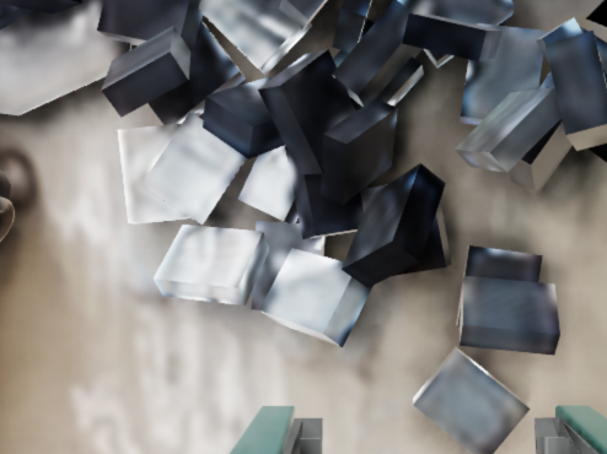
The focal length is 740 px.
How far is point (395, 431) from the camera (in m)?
0.111
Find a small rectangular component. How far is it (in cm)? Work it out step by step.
Pixel: (476, 403)
Opposite edges: (432, 374), (508, 435)
Size in the image = sqrt((508 - 432)^2 + (435 - 374)^2) = 97 px
Real size: about 1.3 cm
Depth = focal length * real size / size in the image = 740 * 1.3 / 97 = 9.9 cm
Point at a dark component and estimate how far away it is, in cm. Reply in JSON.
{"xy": [585, 92], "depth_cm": 7.5}
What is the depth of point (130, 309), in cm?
11.5
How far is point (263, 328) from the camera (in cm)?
11.3
